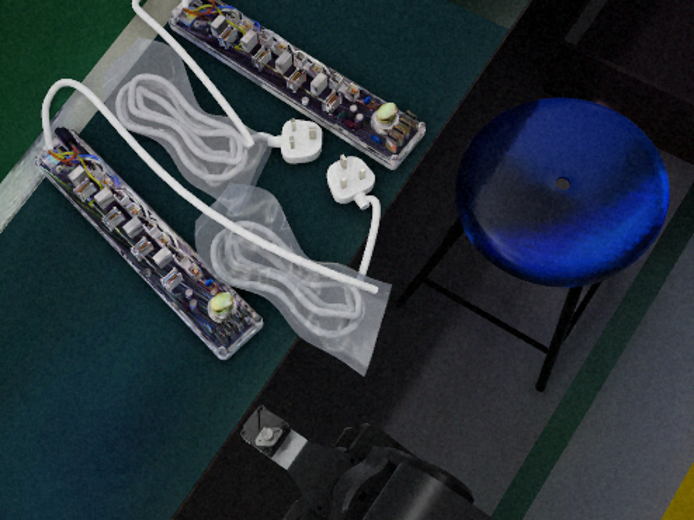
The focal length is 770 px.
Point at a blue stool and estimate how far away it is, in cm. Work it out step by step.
Position in the image: (566, 243)
Opposite edges: (455, 178), (616, 274)
Size in pixels = √((616 − 455)² + (274 − 178)²) = 187 px
True size ≈ 27.3 cm
Distance from the camera = focal length × true size / size in pixels = 770 × 27.3 / 187 = 112.4 cm
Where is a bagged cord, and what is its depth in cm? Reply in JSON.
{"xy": [305, 308], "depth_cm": 79.5}
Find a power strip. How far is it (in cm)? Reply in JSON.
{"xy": [170, 263], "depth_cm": 84.1}
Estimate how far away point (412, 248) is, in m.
1.608
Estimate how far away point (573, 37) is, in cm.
160.3
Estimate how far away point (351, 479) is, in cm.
50.2
